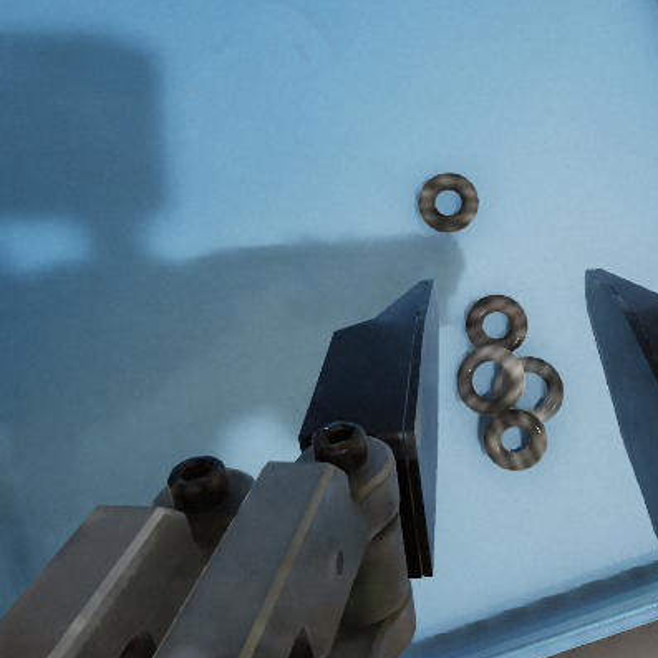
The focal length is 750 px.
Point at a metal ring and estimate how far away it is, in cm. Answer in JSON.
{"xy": [430, 219], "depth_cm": 17.8}
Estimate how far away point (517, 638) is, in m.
0.162
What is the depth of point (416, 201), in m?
0.182
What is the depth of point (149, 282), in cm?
18.4
